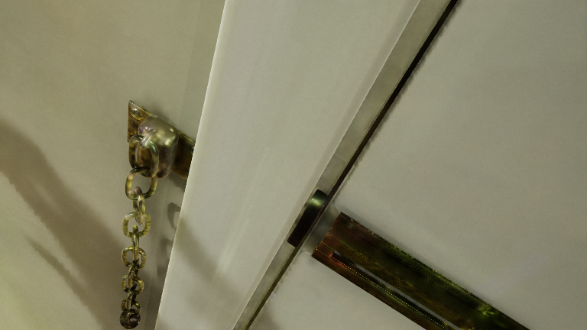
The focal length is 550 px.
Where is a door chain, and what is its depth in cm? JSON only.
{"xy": [128, 315], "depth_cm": 35.8}
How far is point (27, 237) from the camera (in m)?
0.41
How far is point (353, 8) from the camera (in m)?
0.13
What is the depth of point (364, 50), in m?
0.14
